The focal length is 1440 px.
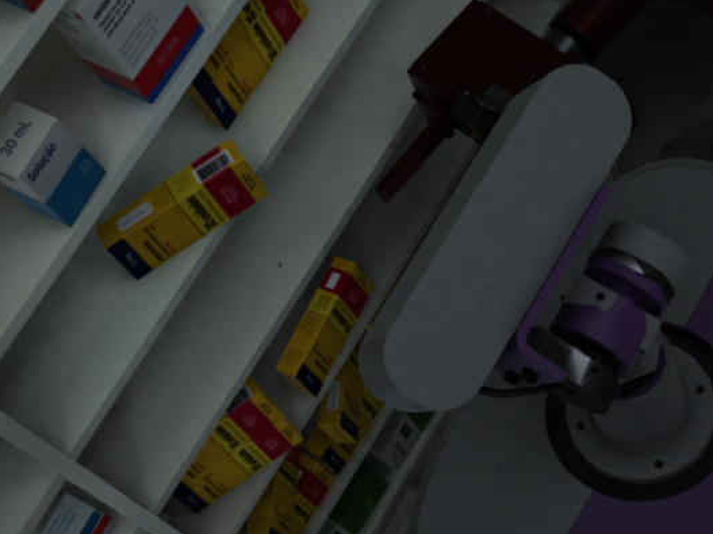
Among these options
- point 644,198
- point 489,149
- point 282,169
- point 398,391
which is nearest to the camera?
point 398,391

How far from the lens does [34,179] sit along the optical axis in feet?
2.945

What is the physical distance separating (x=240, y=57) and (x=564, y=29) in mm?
256

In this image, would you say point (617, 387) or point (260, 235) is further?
point (260, 235)

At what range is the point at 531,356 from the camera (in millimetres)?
559

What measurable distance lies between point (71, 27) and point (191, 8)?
10.9cm

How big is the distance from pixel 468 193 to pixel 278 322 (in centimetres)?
65.4

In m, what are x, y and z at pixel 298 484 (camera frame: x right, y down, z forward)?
(-0.057, 0.212, 1.399)

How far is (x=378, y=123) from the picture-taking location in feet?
4.140

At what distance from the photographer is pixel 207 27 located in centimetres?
98.4

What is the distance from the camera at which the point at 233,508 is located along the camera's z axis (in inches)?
51.29

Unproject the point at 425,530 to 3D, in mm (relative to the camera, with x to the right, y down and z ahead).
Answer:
(33, 127, 696)

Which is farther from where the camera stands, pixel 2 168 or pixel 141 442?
pixel 141 442

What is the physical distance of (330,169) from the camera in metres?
1.256

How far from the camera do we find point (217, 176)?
1.043m

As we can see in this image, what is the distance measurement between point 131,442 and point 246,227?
0.211 meters

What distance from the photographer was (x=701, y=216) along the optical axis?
722 millimetres
